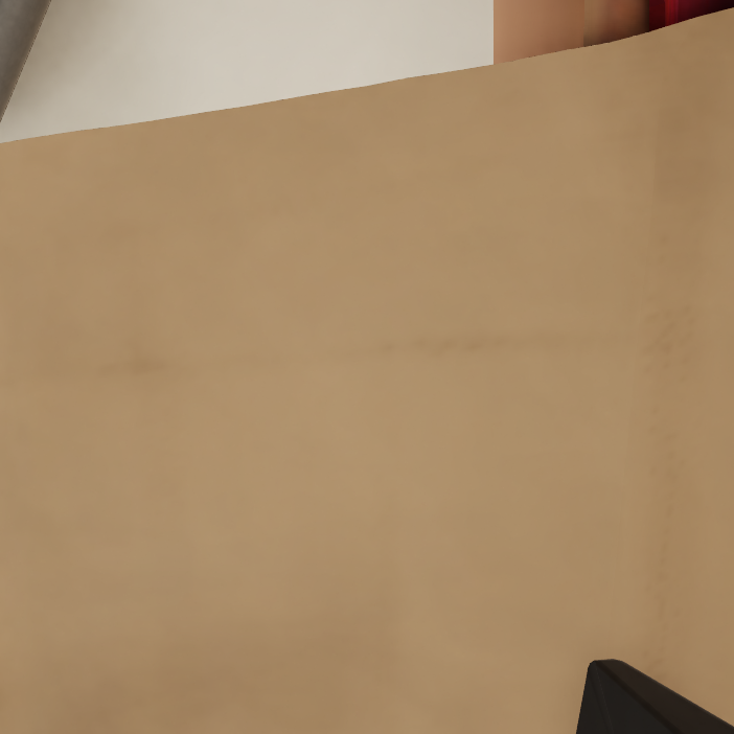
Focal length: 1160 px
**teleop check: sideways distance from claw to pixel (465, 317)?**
35 millimetres right.

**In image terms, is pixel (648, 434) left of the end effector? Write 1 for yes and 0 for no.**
0

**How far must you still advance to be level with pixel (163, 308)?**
Approx. 23 millimetres.

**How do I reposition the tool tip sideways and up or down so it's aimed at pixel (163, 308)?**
2 millimetres right, 34 millimetres up.

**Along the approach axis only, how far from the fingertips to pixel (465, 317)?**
Approx. 27 millimetres.

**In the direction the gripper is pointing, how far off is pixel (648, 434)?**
Approx. 30 millimetres.

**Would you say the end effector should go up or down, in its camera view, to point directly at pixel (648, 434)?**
Up.

